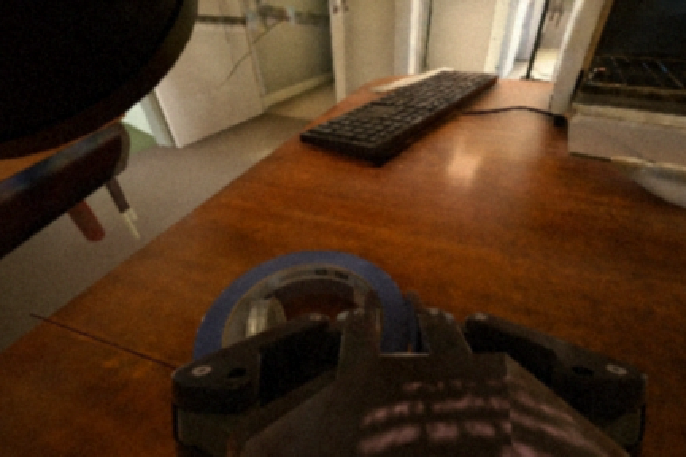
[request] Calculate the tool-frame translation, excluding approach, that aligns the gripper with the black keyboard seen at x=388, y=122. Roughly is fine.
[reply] 1 centimetre right / 17 centimetres up
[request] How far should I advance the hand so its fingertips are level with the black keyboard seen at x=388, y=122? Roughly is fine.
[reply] around 27 centimetres
